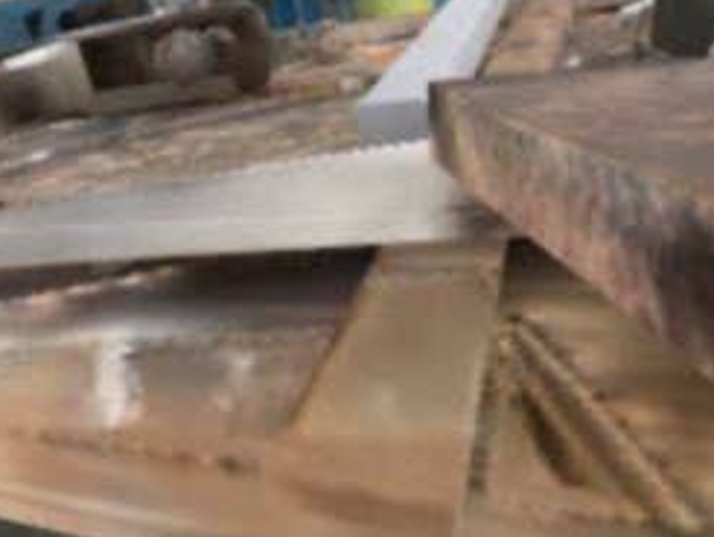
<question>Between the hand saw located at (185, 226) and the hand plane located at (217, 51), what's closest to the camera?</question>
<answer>the hand saw</answer>
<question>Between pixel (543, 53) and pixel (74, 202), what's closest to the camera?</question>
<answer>pixel (74, 202)</answer>
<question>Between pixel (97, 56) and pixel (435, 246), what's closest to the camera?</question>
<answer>pixel (435, 246)</answer>
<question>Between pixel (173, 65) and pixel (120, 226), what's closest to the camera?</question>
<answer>pixel (120, 226)</answer>
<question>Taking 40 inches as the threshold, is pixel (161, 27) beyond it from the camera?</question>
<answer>no</answer>
